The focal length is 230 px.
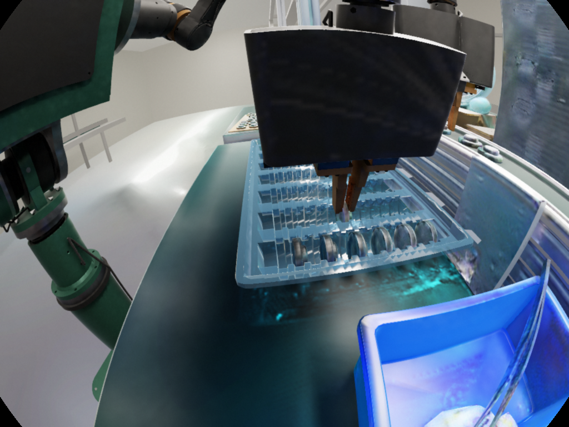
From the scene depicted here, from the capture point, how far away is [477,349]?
11.2 cm

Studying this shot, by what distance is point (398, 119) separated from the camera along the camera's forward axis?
131 mm

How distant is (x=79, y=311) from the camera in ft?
0.941

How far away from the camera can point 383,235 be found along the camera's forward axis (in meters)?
0.181

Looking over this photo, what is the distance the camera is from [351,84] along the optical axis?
11.2 cm

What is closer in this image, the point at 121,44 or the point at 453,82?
the point at 453,82

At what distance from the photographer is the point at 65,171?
26.4 centimetres

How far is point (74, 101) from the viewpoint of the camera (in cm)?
20.4

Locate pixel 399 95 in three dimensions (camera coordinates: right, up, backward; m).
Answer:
(0.070, 0.072, -0.118)

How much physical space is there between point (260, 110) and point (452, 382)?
21.7 cm

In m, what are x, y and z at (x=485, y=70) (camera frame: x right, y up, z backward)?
(0.252, 0.179, -0.173)

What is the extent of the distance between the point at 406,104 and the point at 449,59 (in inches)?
1.75

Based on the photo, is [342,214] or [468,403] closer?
[468,403]

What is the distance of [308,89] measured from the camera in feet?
0.372

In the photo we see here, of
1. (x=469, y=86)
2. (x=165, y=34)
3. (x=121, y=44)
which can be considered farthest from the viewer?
(x=165, y=34)

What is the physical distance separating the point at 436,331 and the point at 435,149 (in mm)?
132

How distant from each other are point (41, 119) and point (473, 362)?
505 millimetres
